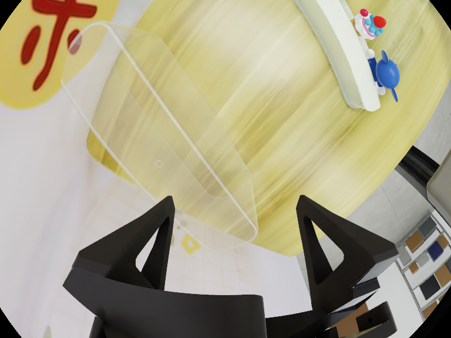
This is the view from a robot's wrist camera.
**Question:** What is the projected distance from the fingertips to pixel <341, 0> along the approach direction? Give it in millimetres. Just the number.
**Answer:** 177

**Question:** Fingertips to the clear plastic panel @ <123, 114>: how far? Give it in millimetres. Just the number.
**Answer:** 120

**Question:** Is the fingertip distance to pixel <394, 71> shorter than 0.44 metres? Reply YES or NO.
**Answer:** YES

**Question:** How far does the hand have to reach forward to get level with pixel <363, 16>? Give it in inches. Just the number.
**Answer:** 4.9

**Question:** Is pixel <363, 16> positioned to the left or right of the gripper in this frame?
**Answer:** right

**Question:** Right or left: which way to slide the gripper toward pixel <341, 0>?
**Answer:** right

